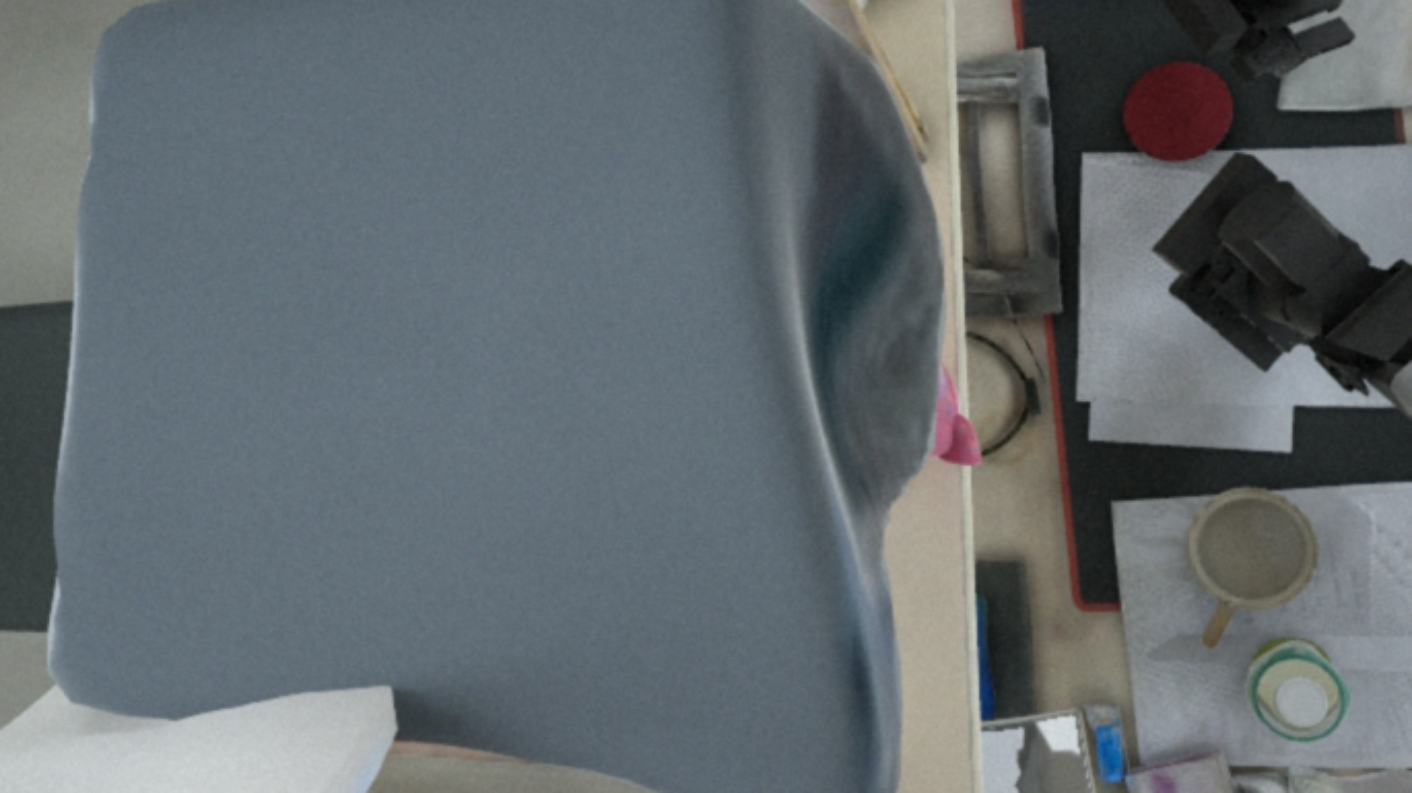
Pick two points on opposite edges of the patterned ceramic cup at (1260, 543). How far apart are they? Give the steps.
Physical span ≈ 9.1 cm
Opposite edges: (1198, 582), (1306, 515)
Span in the image = sqrt((1306 - 1198)^2 + (582 - 515)^2) = 127 px
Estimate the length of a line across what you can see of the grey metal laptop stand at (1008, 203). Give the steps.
Physical span ≈ 23.4 cm
Opposite edges: (1002, 53), (1013, 315)
Span in the image = sqrt((1013 - 1002)^2 + (315 - 53)^2) = 262 px
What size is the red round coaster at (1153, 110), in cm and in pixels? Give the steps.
Physical span ≈ 8.7 cm
Opposite edges: (1140, 150), (1216, 74)
Span in the image = sqrt((1216 - 1140)^2 + (150 - 74)^2) = 107 px
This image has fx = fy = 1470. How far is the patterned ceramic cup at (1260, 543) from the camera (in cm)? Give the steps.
Depth = focal length * physical span / span in the image = 1470 * 9.1 / 127 = 105.3 cm
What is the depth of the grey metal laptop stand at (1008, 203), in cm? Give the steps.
Depth = focal length * physical span / span in the image = 1470 * 23.4 / 262 = 131.3 cm
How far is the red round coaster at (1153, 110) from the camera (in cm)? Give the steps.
Depth = focal length * physical span / span in the image = 1470 * 8.7 / 107 = 119.5 cm
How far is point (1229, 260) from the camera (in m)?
1.069
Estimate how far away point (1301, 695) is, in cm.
94.7
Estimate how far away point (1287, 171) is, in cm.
119.6
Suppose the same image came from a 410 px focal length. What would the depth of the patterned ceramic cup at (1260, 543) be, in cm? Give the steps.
Depth = focal length * physical span / span in the image = 410 * 9.1 / 127 = 29.4 cm
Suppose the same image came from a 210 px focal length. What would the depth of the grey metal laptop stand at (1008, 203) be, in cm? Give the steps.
Depth = focal length * physical span / span in the image = 210 * 23.4 / 262 = 18.8 cm
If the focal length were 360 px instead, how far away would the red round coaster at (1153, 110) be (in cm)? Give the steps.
Depth = focal length * physical span / span in the image = 360 * 8.7 / 107 = 29.3 cm
